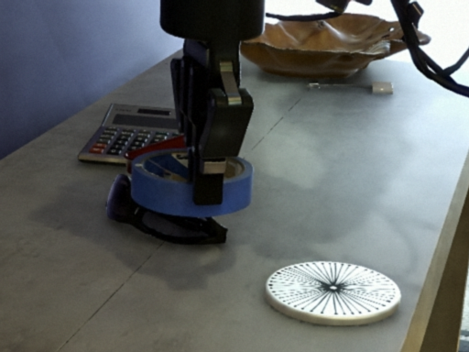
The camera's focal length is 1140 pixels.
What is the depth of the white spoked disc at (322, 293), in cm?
87.2
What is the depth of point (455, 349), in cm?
174.3
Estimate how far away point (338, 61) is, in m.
1.483
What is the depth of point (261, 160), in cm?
118.8
